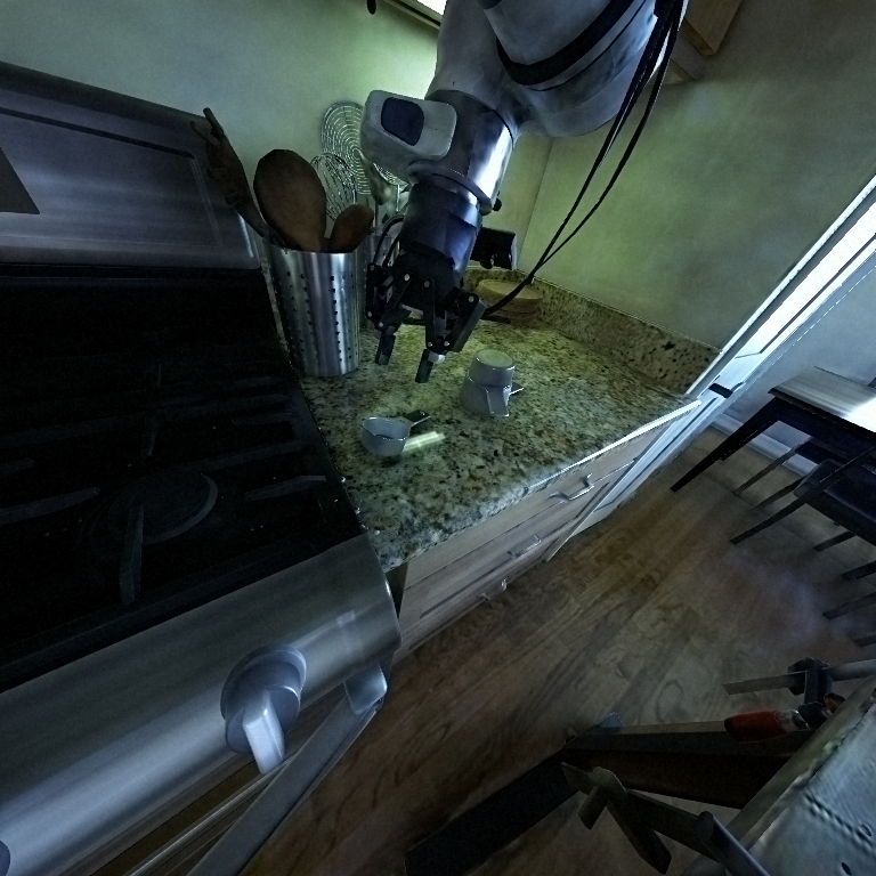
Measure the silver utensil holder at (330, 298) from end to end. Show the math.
Real size ~ 17.3 cm
Edge pixels: (309, 252), (314, 375)
Apparent size = sqrt((314 - 309)**2 + (375 - 252)**2) = 123 px
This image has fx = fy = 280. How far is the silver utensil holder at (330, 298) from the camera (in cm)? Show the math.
Depth = focal length * real size / apparent size = 280 * 17.3 / 123 = 39.4 cm
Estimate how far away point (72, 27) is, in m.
0.35
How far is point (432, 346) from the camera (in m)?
0.29
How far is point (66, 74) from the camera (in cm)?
36.4
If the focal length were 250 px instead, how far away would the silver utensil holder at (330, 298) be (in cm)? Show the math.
Depth = focal length * real size / apparent size = 250 * 17.3 / 123 = 35.2 cm
